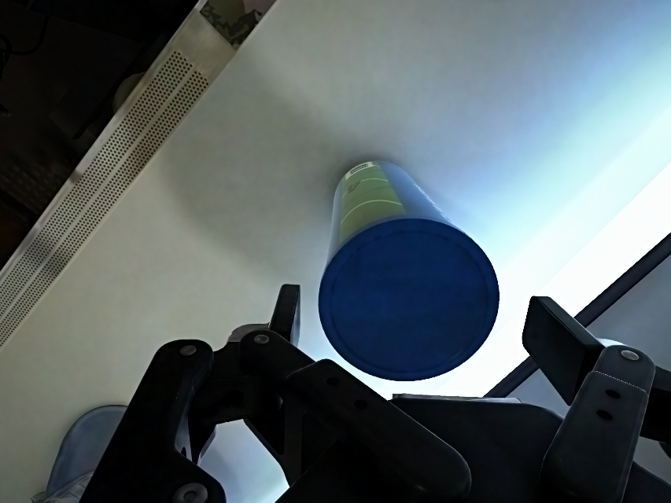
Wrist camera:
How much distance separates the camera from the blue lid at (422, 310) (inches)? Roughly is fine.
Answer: 7 in
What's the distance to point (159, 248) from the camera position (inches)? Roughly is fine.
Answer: 15 in
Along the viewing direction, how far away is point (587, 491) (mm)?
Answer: 66 mm
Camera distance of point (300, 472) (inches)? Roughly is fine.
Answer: 4 in
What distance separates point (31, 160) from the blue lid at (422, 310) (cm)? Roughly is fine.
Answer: 136 cm
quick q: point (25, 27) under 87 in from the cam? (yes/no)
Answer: yes
